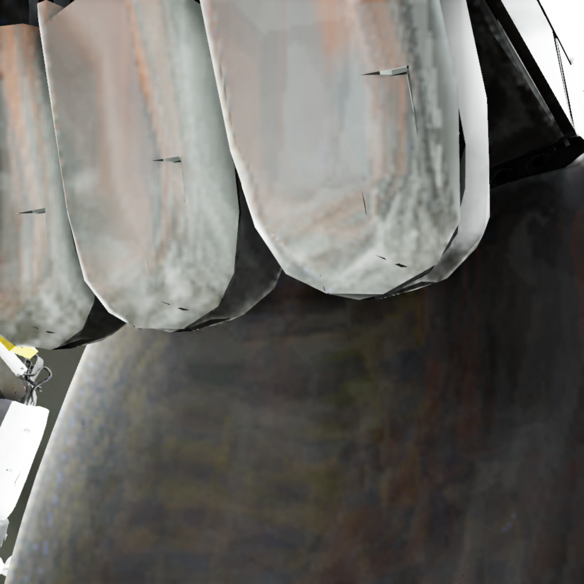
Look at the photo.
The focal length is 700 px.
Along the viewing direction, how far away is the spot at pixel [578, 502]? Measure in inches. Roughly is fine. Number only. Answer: 2
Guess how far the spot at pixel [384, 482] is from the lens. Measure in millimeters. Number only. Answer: 65
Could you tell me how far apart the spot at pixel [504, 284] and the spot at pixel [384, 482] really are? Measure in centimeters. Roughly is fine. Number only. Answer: 2
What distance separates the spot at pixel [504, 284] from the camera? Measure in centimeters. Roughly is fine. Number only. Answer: 7
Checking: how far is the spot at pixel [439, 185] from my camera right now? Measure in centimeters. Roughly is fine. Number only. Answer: 4
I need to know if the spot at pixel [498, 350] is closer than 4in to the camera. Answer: yes
